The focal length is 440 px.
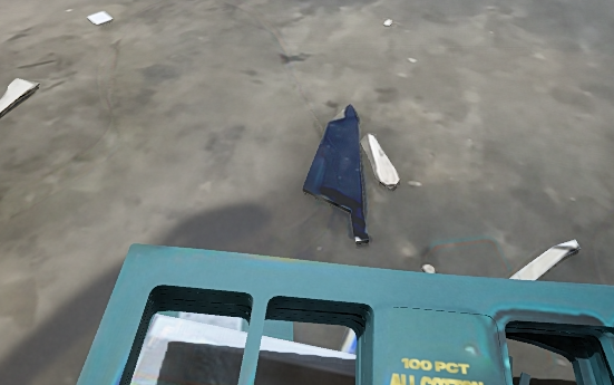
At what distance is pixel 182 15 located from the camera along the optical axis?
0.468 metres

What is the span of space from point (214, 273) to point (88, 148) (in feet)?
0.693

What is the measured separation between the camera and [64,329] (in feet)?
0.783

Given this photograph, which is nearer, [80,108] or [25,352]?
[25,352]

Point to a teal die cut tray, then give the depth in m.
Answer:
[611,347], 0.157 m

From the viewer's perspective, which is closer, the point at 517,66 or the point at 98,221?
the point at 98,221

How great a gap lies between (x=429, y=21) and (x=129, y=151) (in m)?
0.324

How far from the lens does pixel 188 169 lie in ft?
1.046

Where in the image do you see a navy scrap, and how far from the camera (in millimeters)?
[341,174], 310 millimeters

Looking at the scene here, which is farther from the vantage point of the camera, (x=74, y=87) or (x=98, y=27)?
(x=98, y=27)

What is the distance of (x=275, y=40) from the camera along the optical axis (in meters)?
0.436

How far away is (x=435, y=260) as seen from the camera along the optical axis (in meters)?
0.267

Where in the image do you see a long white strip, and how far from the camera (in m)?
[19, 85], 0.380 m

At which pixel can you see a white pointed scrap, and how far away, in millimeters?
[391,175], 311 millimeters

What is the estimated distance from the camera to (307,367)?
0.218 metres

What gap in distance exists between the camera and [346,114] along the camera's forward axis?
1.163 ft

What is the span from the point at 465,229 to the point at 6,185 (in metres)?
0.308

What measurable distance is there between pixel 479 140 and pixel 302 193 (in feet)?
0.483

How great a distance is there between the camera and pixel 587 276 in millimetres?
259

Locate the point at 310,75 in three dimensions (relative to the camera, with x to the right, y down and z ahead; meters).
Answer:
(0.003, -0.104, 0.397)

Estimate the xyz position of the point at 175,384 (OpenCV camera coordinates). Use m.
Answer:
(-0.063, 0.092, 0.214)
